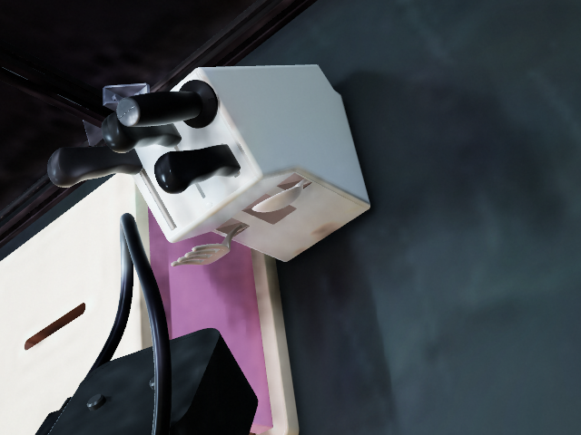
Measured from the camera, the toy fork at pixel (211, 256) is 43.9 cm away.
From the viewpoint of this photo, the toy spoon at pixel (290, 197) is 41.0 cm away.
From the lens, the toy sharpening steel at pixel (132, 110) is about 36.3 cm away.
